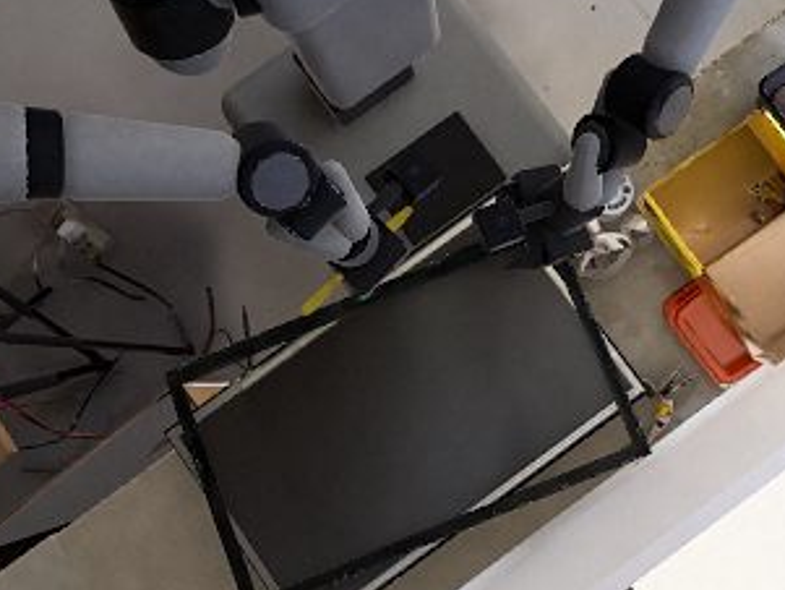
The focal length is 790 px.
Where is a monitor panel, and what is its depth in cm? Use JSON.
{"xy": [460, 392], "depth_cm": 90.1}
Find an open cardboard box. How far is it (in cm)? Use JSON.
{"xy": [755, 223], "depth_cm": 96.0}
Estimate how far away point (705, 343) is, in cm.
94.7
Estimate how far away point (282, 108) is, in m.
1.371
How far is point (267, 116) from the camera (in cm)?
137.0
